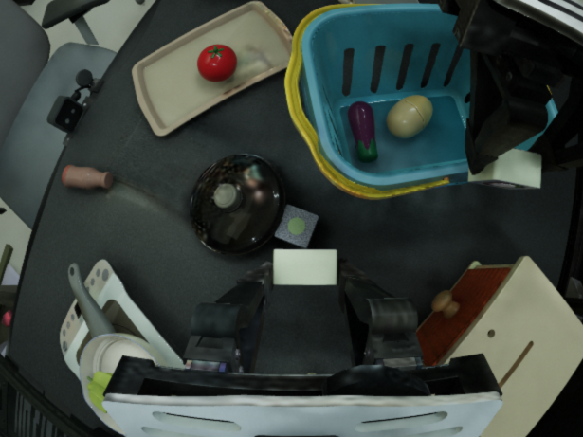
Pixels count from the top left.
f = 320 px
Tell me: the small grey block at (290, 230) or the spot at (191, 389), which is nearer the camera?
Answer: The spot at (191, 389).
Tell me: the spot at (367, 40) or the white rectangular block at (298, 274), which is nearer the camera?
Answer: The white rectangular block at (298, 274).
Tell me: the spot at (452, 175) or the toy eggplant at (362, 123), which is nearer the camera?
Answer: The spot at (452, 175).
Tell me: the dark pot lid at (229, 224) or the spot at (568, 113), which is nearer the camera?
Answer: The spot at (568, 113).
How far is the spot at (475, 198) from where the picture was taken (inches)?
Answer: 13.6 inches.
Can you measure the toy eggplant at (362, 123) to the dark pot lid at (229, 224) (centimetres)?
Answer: 18.0 centimetres.
